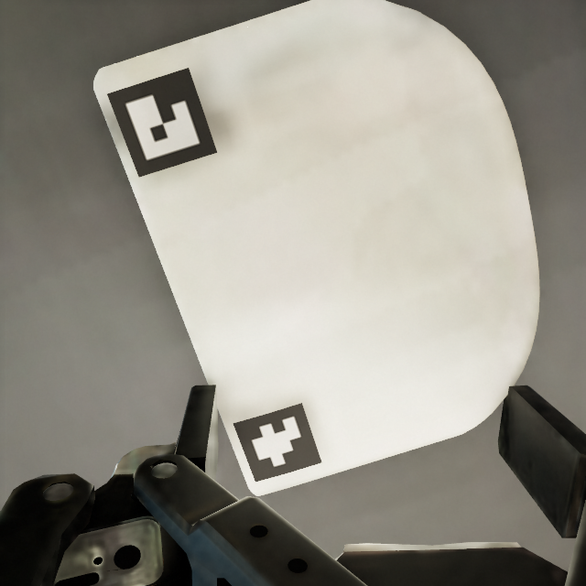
From the lens, the white dough scraper near (281,222) is about 14 cm away.
Looking at the spot at (247,242) and the spot at (554,324), the camera sits closer to the spot at (247,242).
The z-distance from the camera to the spot at (208,101) is 13 cm.
The camera depth at the spot at (297,545) is 8 cm.
In this photo, of the spot at (392,277) and the spot at (582,92), the more distant one is the spot at (582,92).
The depth of the spot at (91,432) is 20 cm.
From the spot at (297,545) to the white dough scraper near (281,222) it is 8 cm.
